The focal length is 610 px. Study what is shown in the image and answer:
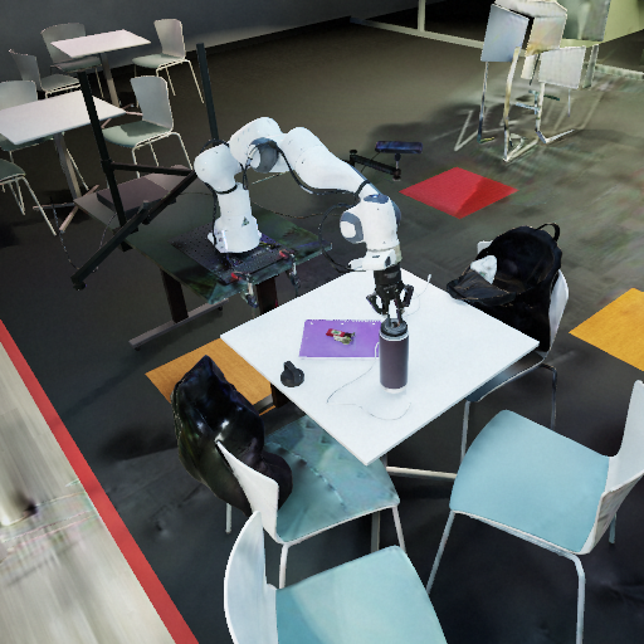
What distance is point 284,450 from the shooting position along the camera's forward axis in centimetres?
200.9

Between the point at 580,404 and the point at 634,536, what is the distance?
676mm

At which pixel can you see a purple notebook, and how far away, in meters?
[311, 337], 2.044 meters

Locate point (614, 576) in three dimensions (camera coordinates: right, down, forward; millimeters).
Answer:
(1008, 878, 2096)

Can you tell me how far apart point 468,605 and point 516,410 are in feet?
3.18

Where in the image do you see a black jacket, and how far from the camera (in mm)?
(195, 409), 1582 mm

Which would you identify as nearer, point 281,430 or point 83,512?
point 281,430

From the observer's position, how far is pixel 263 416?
110.03 inches

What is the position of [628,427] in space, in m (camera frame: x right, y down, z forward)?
(0.912, 0.313, 1.811)

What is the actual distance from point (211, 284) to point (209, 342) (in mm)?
1128

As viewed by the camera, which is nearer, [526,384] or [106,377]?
[526,384]

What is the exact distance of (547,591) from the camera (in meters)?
2.07

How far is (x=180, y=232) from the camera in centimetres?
251.8

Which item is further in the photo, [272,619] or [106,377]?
[106,377]

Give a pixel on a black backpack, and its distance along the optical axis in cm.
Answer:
(513,252), 233.9 cm

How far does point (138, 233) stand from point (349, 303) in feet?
3.17

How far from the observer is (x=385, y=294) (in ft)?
5.40

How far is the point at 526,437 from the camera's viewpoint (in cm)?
198.7

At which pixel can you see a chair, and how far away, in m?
(528,467), 1.897 m

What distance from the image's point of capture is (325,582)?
1.62 metres

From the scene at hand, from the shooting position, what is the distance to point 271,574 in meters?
2.17
